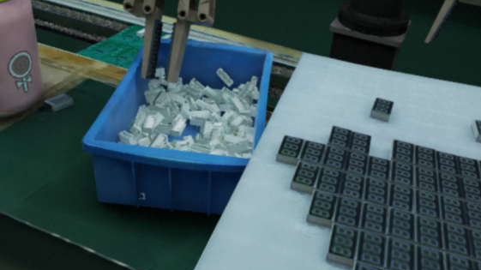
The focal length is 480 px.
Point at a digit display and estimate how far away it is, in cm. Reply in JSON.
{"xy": [376, 192], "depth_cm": 29.7}
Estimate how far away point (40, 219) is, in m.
0.357
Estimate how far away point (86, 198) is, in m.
0.381
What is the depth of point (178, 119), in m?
0.415
